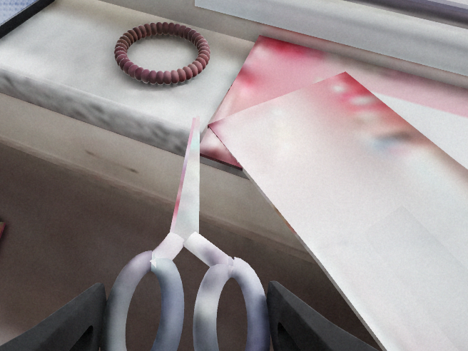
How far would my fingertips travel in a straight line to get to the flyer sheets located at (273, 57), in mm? Distance is 215 mm.
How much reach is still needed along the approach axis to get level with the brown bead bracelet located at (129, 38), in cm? Roughly 19.3 cm.
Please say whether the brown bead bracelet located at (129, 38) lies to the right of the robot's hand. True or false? False.
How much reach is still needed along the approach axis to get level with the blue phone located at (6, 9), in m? About 0.222 m.
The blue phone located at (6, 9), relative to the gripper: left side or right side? Easy: left.
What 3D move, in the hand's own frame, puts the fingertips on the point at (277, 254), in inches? Move 4.1 in right, 4.7 in down and 7.4 in forward.
